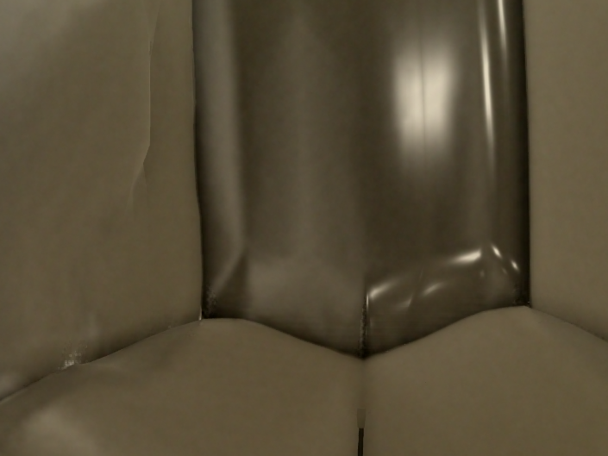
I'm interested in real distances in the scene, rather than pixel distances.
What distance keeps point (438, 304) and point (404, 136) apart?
0.05 meters

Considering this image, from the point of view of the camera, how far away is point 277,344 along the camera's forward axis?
0.13 meters

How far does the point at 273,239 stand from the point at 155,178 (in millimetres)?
43

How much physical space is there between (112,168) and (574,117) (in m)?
0.09

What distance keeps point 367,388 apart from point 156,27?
0.10m

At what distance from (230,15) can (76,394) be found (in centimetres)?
13.1

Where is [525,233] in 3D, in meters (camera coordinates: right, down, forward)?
(0.066, 0.002, 0.140)

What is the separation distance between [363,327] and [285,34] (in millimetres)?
97

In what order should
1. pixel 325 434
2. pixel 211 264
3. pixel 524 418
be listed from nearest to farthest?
1. pixel 524 418
2. pixel 325 434
3. pixel 211 264

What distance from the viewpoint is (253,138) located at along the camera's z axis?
152 millimetres

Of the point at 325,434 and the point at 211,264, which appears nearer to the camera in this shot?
the point at 325,434

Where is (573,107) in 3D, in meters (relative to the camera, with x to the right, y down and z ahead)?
(0.061, -0.027, 0.104)

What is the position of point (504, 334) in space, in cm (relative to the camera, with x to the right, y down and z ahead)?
(4.4, 2.3, 10.2)

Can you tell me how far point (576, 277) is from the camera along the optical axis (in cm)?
9.8

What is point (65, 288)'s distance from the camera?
7.0cm

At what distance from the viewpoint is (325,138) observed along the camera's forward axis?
156 mm

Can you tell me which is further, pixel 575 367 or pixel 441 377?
pixel 441 377

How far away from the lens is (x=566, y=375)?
6.9 centimetres

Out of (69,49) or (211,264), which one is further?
(211,264)

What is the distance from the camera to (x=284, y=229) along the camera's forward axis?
0.493ft

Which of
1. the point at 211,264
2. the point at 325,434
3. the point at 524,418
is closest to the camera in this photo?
the point at 524,418

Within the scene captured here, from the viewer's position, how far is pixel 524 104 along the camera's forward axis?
0.472ft

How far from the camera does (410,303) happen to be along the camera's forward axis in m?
0.15
